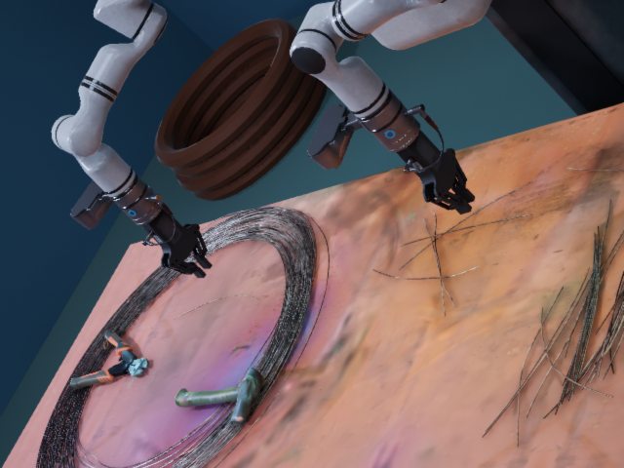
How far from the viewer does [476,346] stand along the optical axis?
2.106 meters

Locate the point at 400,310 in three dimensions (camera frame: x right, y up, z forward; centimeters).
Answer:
(12.7, -11.0, 230.1)

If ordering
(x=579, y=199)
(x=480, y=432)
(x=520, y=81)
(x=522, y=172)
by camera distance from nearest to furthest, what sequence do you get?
(x=480, y=432)
(x=579, y=199)
(x=522, y=172)
(x=520, y=81)

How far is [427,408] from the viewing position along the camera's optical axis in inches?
82.46

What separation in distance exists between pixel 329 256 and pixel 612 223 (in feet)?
2.001

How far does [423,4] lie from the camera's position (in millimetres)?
1929

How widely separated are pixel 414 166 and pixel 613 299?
1.154 feet

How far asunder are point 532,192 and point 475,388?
344 millimetres

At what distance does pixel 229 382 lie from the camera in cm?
252.6

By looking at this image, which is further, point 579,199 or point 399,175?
point 399,175

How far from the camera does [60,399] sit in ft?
9.645

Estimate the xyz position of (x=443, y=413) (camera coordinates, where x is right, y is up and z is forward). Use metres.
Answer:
(0.169, -0.232, 2.061)

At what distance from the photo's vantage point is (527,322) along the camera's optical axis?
81.07 inches

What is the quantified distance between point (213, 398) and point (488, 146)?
0.574 metres

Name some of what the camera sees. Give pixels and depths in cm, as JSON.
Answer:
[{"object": "hammer", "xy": [254, 385], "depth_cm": 240.6}]

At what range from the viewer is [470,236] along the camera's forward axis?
229.6 centimetres

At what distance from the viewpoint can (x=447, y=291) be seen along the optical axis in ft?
7.333

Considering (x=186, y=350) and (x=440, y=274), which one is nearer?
(x=440, y=274)
